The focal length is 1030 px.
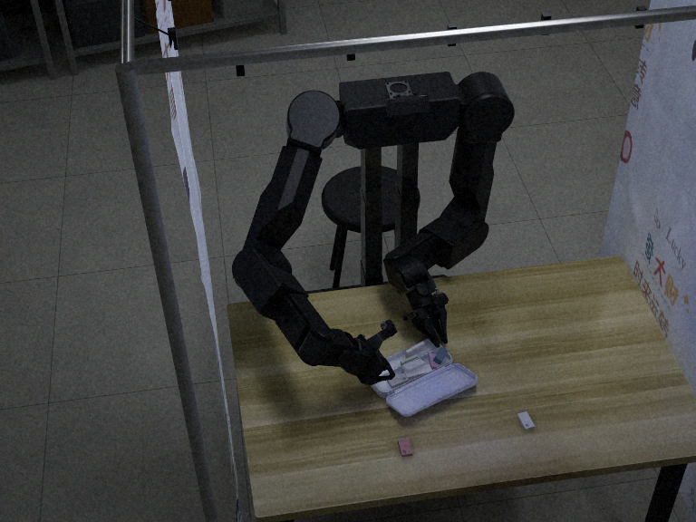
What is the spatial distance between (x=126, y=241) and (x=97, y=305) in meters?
0.344

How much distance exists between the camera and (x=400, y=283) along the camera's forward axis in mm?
2395

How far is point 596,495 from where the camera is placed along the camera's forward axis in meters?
2.988

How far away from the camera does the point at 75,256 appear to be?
12.479ft

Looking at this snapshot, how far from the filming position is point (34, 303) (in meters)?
3.624

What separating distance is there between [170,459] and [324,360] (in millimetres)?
1161

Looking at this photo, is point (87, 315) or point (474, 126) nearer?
point (474, 126)

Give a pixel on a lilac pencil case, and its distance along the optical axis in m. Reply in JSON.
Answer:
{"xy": [419, 396], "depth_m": 2.295}

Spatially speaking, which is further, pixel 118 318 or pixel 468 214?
pixel 118 318

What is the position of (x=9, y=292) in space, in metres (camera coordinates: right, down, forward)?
(-1.207, 0.111, 3.667)

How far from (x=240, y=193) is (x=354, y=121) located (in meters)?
1.801

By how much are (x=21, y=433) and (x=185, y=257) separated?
905 millimetres

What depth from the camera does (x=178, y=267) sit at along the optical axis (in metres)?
3.745

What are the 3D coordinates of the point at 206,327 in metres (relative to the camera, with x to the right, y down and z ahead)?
(-0.485, 0.228, 3.519)

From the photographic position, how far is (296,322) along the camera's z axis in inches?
84.80

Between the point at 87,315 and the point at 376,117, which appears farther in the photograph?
the point at 87,315

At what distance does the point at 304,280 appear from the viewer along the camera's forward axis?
12.079 ft

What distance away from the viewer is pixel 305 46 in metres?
1.333
